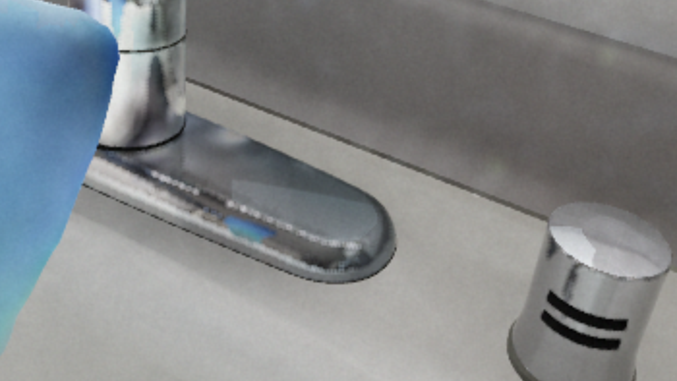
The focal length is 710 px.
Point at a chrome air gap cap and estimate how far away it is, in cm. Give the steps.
Position in the image: (604, 306)
Endpoints: (530, 287), (647, 326)
Apparent size = sqrt((647 - 530)^2 + (326 - 287)^2) = 123 px
True size: about 3.8 cm
Depth = focal length * true size / apparent size = 710 * 3.8 / 123 = 21.9 cm
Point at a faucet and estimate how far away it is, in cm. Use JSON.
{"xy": [157, 169], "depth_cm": 28.4}
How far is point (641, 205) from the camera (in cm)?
34.3
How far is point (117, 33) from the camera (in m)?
0.268
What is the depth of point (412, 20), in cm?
36.0
